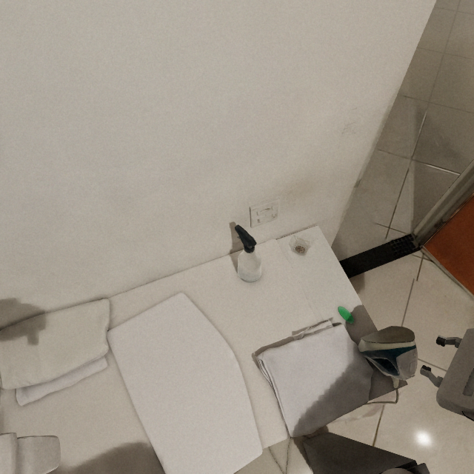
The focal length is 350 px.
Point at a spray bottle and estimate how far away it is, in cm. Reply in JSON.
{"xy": [250, 263], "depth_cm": 102.1}
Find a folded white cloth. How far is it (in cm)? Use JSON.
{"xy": [338, 380], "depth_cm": 95.6}
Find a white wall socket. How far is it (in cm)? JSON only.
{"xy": [268, 212], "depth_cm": 100.8}
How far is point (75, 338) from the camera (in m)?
1.02
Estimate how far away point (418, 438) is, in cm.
168.3
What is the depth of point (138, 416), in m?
0.96
